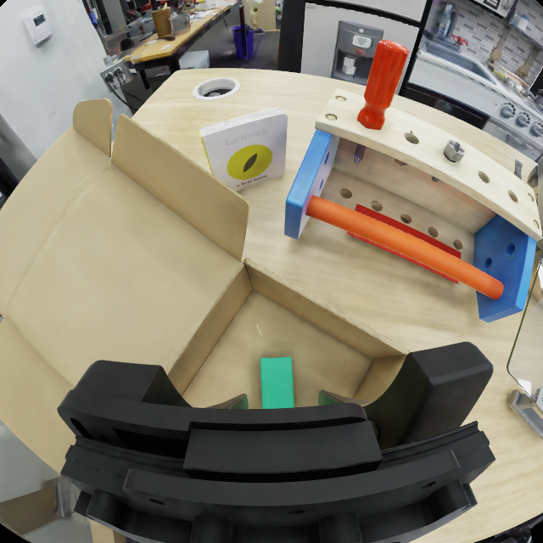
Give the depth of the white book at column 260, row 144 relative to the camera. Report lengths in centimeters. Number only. 25.2
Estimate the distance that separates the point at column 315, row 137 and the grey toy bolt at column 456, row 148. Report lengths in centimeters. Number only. 13.1
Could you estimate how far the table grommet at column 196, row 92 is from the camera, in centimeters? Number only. 40.1
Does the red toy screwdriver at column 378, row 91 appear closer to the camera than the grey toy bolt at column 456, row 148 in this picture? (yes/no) Yes.
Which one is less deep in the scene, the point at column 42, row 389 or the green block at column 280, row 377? point at column 42, row 389
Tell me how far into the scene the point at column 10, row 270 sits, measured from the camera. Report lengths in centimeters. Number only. 14.1
